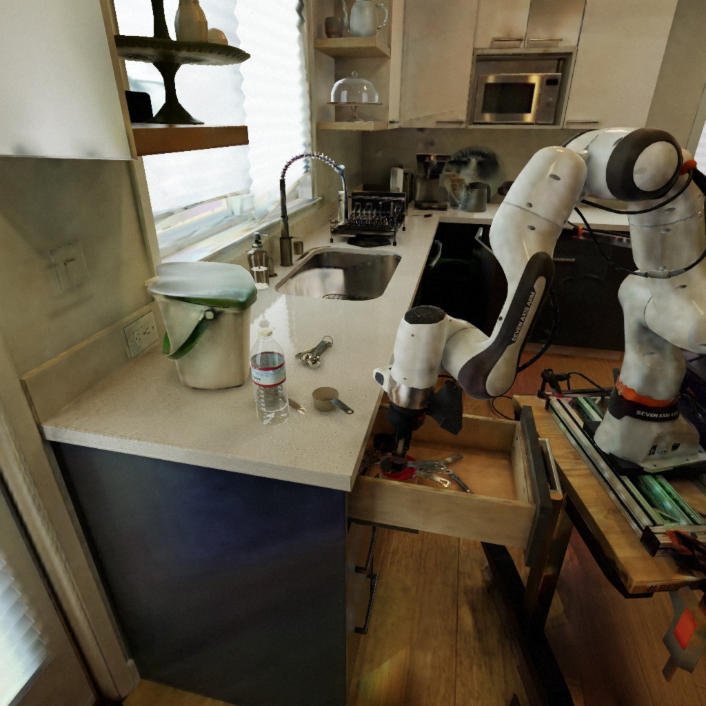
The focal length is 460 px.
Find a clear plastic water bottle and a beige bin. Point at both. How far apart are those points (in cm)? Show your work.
Clear plastic water bottle: at (273, 372), depth ≈ 83.5 cm
Beige bin: at (218, 318), depth ≈ 92.7 cm
Difference in the image plane ≈ 16.4 cm
Depth difference = 92.7 − 83.5 = 9.2 cm
Straight-line distance = √(difference in the image plane² + depth difference²) = √(16.4² + 9.2²) = 18.8 cm
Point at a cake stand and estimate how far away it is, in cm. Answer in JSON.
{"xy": [174, 54], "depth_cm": 79.6}
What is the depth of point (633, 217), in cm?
80.7
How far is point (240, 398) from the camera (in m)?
0.992
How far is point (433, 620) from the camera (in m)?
1.497
